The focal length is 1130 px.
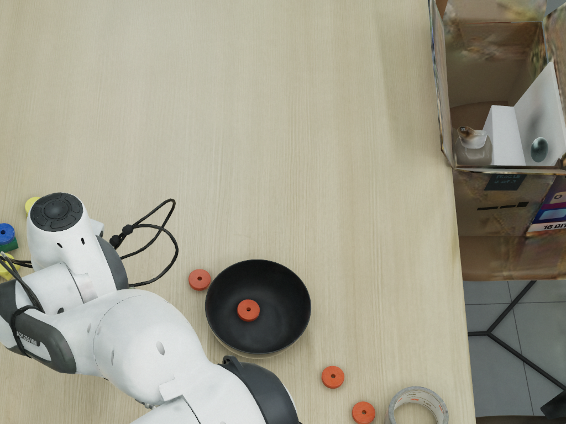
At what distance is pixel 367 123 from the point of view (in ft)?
6.867

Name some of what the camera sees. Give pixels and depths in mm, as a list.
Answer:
- grey tape roll (409, 396): 1780 mm
- orange ring (359, 419): 1776 mm
- black bowl (260, 276): 1877 mm

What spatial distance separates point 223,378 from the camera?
46.58 inches

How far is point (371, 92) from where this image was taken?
6.996 ft

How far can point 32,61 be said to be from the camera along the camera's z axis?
2.115 meters

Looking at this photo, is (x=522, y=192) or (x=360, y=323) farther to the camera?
(x=522, y=192)

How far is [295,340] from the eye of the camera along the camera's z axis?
1.776 metres

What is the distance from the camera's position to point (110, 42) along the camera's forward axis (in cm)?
215.2

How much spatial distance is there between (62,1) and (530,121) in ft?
3.100

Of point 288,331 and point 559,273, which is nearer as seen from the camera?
point 288,331

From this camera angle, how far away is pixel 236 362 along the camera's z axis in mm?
1196

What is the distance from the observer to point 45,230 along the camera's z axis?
1.463 metres

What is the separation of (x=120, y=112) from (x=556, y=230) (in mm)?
920

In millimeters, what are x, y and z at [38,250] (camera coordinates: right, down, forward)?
(-325, 51, 1500)

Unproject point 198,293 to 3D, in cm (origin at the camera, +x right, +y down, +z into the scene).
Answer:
(-14.2, 13.7, 188.3)

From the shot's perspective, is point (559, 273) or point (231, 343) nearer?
point (231, 343)

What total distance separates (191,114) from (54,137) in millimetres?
252

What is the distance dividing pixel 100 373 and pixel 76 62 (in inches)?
38.36
